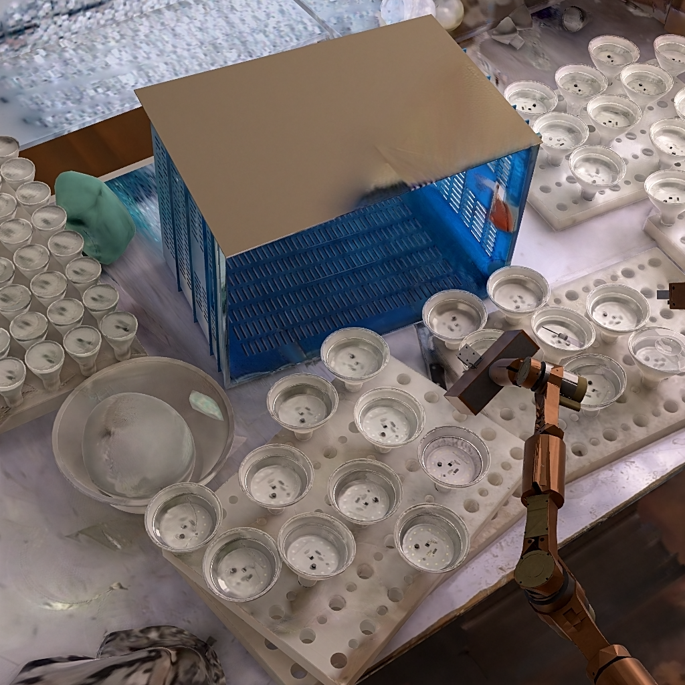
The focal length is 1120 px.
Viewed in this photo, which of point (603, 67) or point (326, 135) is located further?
point (603, 67)

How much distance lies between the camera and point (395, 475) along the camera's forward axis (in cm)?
177.0

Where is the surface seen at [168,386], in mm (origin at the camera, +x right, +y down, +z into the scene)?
(-305, 77, 1959)

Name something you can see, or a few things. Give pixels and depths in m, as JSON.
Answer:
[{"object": "small white lamps", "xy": [51, 217], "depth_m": 2.059}, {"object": "white lamp housing", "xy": [462, 457], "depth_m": 1.833}, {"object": "blue plastic crate", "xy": [302, 156], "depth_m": 1.861}]

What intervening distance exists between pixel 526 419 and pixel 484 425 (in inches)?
3.99

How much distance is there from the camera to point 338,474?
5.816 feet

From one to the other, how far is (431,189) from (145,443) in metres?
0.931

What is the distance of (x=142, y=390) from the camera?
1.963 meters

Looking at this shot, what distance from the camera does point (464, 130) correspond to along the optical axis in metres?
1.926

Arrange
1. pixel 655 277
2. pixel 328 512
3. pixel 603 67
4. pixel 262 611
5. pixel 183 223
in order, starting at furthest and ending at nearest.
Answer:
1. pixel 603 67
2. pixel 655 277
3. pixel 183 223
4. pixel 328 512
5. pixel 262 611

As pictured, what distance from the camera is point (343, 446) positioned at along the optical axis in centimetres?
190.4

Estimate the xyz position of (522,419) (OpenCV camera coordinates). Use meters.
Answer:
(0.324, 0.139, 2.007)

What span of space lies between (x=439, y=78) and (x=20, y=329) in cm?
86.1

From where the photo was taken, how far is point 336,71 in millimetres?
2014

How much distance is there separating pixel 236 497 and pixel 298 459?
5.08 inches

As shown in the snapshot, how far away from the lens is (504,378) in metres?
1.722

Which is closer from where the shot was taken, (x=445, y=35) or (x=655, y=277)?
(x=445, y=35)

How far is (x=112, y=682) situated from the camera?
63.03 inches
